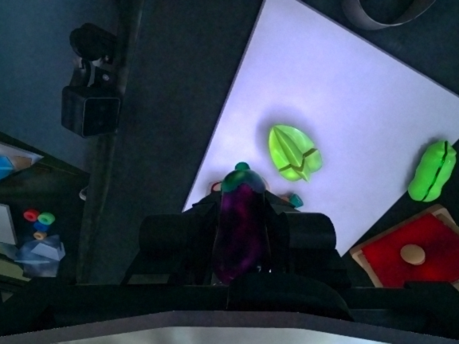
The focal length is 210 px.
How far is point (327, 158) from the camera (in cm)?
27.0
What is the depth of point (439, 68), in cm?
22.6
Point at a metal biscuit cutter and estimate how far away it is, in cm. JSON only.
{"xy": [413, 11], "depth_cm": 18.9}
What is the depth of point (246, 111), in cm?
24.2
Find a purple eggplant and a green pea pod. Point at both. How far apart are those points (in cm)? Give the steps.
Purple eggplant: at (245, 223), depth ≈ 12.1 cm
Green pea pod: at (444, 170), depth ≈ 24.4 cm
Offset in the image plane ≈ 23.6 cm
Depth offset = 24.4 - 12.1 = 12.3 cm
Straight-line distance = √(offset in the image plane² + depth offset²) = √(23.6² + 12.3²) = 26.6 cm
